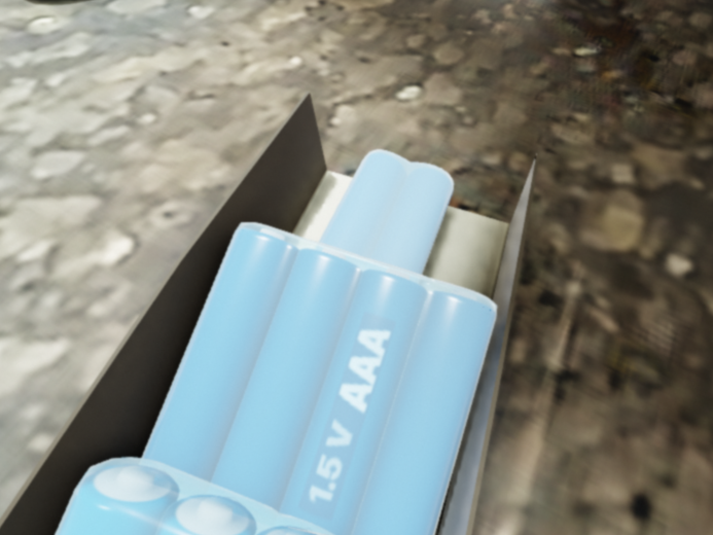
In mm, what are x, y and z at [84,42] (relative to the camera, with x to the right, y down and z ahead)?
(-75, -64, 118)

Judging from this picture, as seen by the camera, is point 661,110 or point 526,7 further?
point 526,7

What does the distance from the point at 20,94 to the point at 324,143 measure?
0.08m

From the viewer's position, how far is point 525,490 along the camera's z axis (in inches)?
2.42

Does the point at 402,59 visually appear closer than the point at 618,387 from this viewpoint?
No

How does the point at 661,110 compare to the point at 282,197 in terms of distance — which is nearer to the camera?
the point at 282,197

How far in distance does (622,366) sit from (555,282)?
0.02 metres

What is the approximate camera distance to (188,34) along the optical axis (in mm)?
119

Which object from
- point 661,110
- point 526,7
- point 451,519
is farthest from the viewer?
point 526,7

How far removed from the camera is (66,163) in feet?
0.32

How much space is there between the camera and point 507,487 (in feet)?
0.20

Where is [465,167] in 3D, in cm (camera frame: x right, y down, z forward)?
(2.8, -2.5, 9.2)

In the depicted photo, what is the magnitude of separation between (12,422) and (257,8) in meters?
0.12

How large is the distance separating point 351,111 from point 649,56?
3.69 inches

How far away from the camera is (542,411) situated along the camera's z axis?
6.7 cm

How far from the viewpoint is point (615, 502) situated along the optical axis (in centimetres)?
6.0

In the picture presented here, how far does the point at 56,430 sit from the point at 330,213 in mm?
61

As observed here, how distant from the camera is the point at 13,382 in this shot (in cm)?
7.5

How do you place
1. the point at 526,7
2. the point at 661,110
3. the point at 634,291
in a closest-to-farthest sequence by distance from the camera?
1. the point at 634,291
2. the point at 661,110
3. the point at 526,7

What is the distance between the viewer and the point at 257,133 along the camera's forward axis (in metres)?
0.10

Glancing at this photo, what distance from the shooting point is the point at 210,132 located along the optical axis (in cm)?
10.1

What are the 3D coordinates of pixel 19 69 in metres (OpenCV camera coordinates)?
(-0.088, -0.053, 0.114)

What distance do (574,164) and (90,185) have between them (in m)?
0.11
